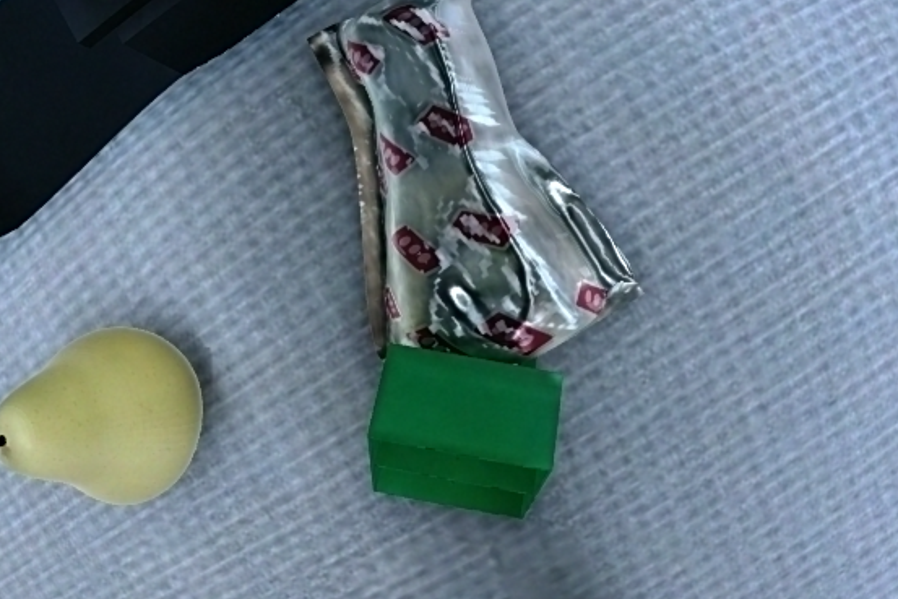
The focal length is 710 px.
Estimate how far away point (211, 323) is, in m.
0.307
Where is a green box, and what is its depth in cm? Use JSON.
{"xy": [449, 443], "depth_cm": 23.6}
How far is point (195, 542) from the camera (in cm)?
33.2
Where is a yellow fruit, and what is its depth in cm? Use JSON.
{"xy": [120, 421], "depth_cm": 25.2}
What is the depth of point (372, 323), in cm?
27.8
